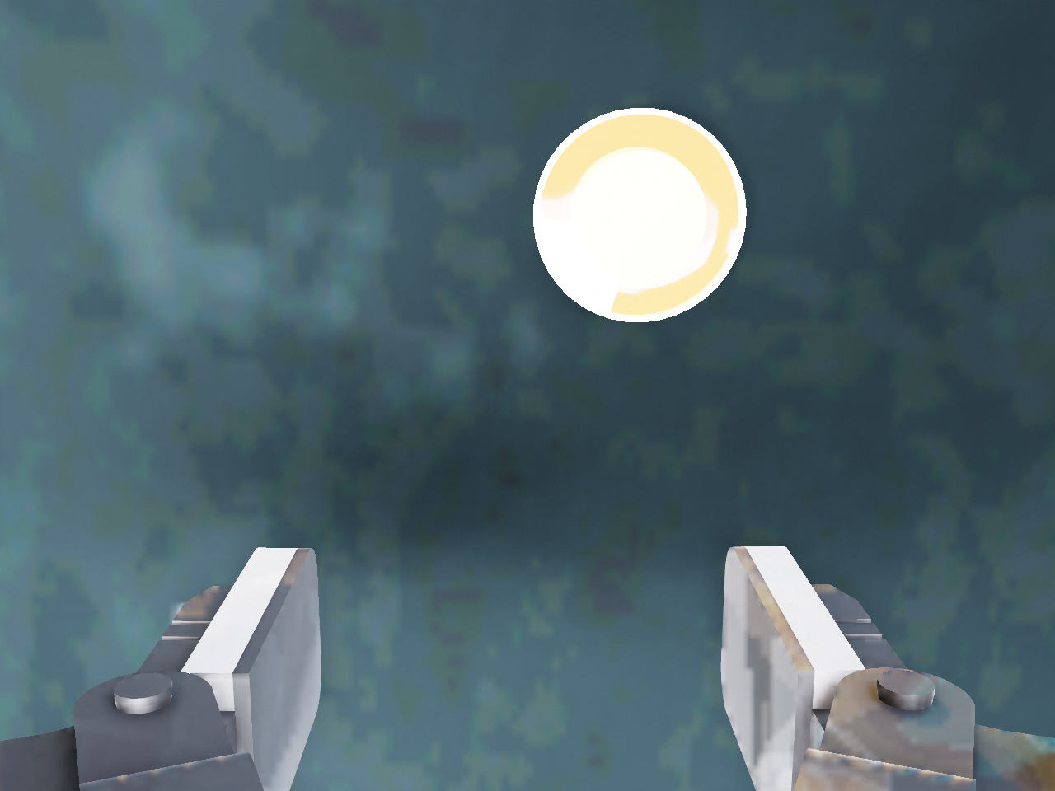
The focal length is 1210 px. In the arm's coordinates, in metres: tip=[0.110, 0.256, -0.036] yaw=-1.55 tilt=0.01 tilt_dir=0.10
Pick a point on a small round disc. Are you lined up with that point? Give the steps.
Small round disc: pixel (601, 238)
Where the gripper would land: (520, 538)
Offset right in the picture ~ 0.011 m
Offset up in the picture ~ 0.046 m
Picture right, in the arm's axes = (cos(yaw), sin(yaw)) = (cos(-1.55), sin(-1.55)) = (0.021, -1.000)
Picture up, in the arm's axes = (-sin(yaw), cos(yaw)) = (1.000, 0.021)
Move = offset right * picture right + offset up * picture up = 0.011 * (0.021, -1.000) + 0.046 * (1.000, 0.021) = (0.046, -0.010) m
New position = tip + move = (0.110, 0.256) + (0.046, -0.010) = (0.156, 0.246) m
Distance to move = sqrt(0.046**2 + (-0.010)**2) = 0.047 m
Lined up (within 0.02 m)? 0.047 >= 0.02, so no
